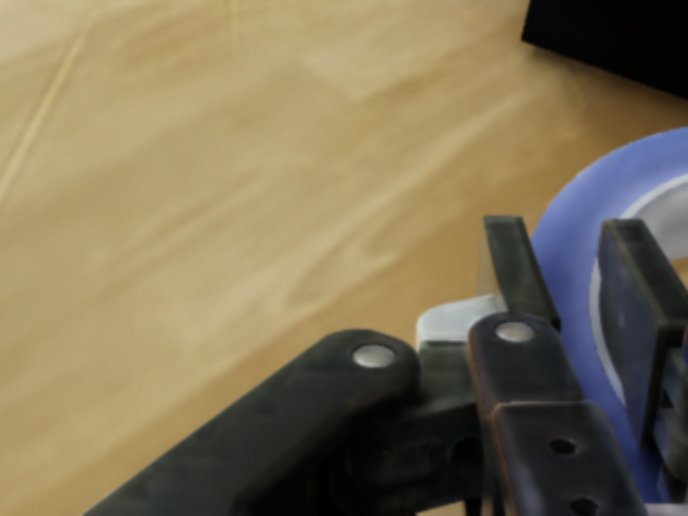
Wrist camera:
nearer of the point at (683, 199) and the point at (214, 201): the point at (683, 199)
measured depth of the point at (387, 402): 11.7 cm
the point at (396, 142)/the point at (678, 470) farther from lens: the point at (396, 142)
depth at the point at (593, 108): 32.1 cm
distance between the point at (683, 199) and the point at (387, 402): 9.6 cm
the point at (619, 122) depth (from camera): 31.7 cm
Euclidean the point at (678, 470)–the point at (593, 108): 20.6 cm
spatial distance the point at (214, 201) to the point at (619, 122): 13.2 cm
